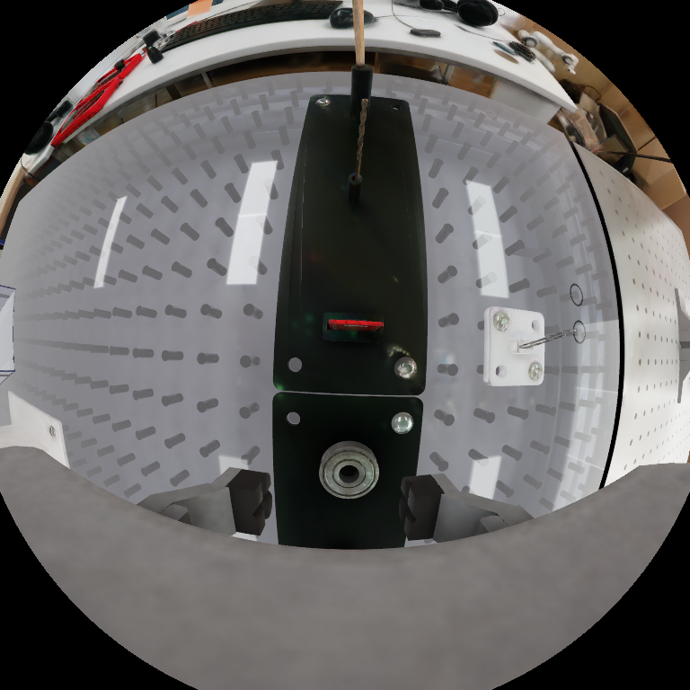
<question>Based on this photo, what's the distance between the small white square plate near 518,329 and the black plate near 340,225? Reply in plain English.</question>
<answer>Measured point to point, the small white square plate near 518,329 and the black plate near 340,225 are 106 mm apart.</answer>
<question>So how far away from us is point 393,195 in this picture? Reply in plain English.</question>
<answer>Point 393,195 lies at roughly 118 mm from the camera.</answer>
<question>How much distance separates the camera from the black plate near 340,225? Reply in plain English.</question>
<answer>From the viewpoint of this photo, the black plate near 340,225 is 117 mm away.</answer>
